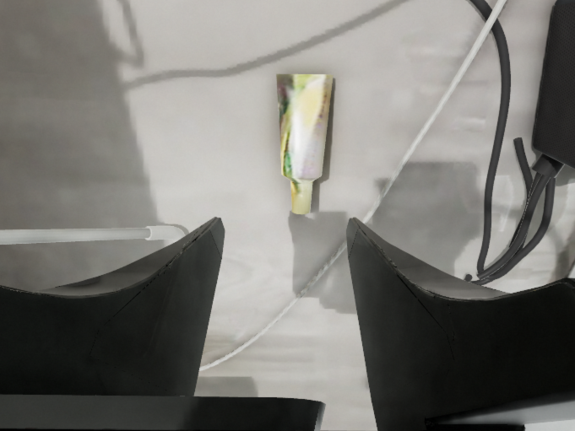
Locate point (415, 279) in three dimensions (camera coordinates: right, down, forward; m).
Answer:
(0.031, 0.015, 0.078)

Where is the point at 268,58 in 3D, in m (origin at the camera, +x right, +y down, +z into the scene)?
(-0.010, -0.090, 0.189)

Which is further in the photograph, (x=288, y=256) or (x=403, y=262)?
(x=288, y=256)

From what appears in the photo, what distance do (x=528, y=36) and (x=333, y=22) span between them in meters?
0.10

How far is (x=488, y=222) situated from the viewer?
225mm

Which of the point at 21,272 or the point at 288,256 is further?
the point at 21,272

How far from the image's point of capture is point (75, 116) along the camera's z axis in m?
0.21

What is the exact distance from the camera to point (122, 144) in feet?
0.72

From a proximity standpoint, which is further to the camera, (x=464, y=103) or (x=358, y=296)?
(x=464, y=103)

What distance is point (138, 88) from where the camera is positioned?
0.20 m

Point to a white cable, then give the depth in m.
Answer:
(481, 37), 0.170 m

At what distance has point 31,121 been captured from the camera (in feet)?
0.71

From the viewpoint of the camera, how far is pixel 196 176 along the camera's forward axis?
228 millimetres

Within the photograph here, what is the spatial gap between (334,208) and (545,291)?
197mm

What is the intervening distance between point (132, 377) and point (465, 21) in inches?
8.44

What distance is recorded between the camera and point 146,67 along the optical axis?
19.6 cm

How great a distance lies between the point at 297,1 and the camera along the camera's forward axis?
0.17m

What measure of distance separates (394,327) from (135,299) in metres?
0.06

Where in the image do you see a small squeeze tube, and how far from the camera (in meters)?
[304, 152], 0.192 meters
